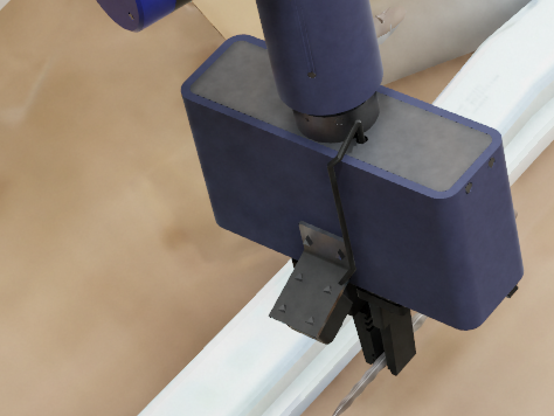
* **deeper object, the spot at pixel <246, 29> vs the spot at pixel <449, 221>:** the spot at pixel <246, 29>
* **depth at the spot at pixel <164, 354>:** 1.5 m
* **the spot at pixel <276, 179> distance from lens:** 1.3 m
